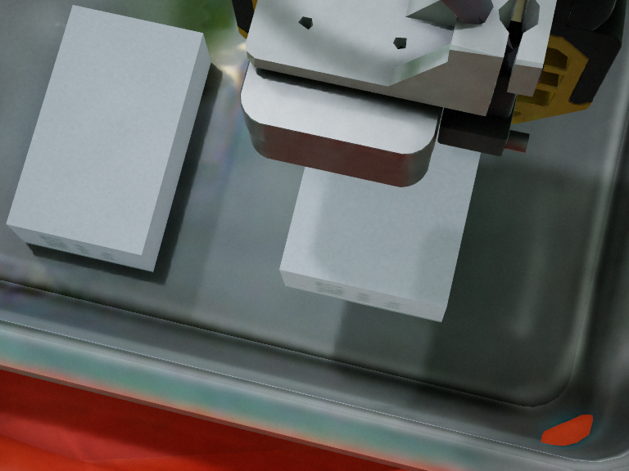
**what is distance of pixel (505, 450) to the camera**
365 mm

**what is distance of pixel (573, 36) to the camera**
319 mm

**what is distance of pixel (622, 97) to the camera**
455 mm

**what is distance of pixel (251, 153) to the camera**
453 mm

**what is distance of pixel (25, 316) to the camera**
428 mm

